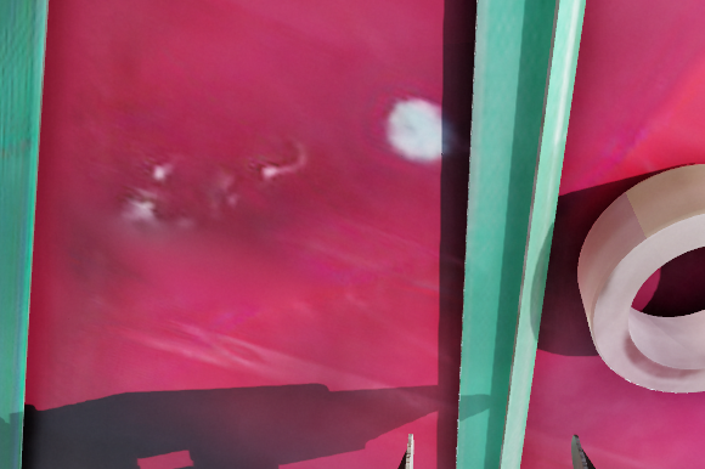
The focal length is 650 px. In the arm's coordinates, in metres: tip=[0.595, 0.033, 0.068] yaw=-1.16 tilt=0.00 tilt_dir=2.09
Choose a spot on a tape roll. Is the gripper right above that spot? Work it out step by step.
Tape roll: at (629, 241)
Going straight down, the gripper lands at: (489, 385)
Offset right in the picture ≈ 0.021 m
Offset up in the picture ≈ 0.044 m
Picture right, in the arm's axes = (cos(yaw), sin(yaw)) = (cos(-1.16), sin(-1.16)) = (0.399, -0.917)
Picture up, in the arm's axes = (-sin(yaw), cos(yaw)) = (0.917, 0.399)
Move = offset right * picture right + offset up * picture up = 0.021 * (0.399, -0.917) + 0.044 * (0.917, 0.399) = (0.049, -0.002) m
New position = tip + move = (0.595, 0.033) + (0.049, -0.002) = (0.644, 0.031) m
Distance to move = sqrt(0.049^2 + (-0.002)^2) = 0.049 m
Lined up (within 0.02 m)? 0.049 >= 0.02, so no
